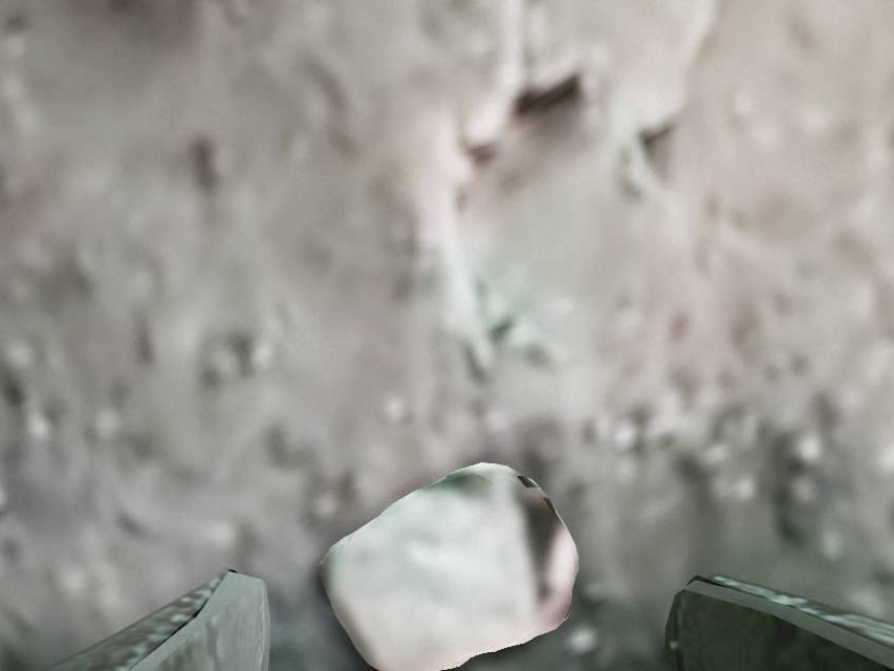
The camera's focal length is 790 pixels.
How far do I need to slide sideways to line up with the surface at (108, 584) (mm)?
left: 47
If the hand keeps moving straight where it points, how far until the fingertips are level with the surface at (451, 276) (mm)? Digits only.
30
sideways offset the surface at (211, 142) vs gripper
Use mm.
left: 31
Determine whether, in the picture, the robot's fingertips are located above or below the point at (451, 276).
below
